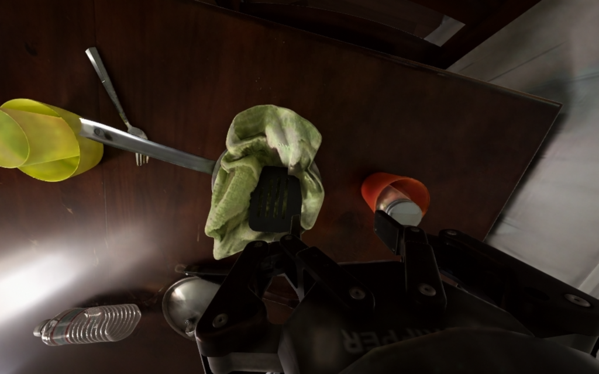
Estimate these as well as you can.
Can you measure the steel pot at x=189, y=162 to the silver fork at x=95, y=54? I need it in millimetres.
235 mm.
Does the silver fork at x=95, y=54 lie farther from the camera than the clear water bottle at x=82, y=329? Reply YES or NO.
NO.
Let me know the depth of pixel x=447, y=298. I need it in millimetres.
68 mm.
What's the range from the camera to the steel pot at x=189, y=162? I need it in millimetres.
244 mm.
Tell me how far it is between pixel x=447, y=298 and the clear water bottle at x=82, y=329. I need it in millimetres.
608 mm.
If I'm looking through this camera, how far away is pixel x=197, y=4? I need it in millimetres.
257 mm.
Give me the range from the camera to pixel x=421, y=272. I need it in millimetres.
72 mm.
